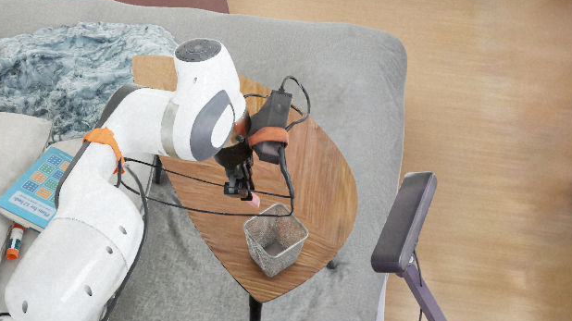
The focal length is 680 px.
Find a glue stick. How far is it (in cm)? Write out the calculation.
Position in the image: (18, 234)
Edge pixels: (10, 258), (18, 228)
Span in the image = sqrt((18 - 10)^2 + (258 - 228)^2) = 31 px
Physical span: about 7.8 cm
Depth = focal length * physical span / span in the image = 680 * 7.8 / 31 = 171.1 cm
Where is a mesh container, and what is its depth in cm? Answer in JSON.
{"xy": [270, 253], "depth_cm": 137.6}
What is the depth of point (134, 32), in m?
2.39
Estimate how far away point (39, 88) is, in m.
2.22
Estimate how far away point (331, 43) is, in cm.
243.1
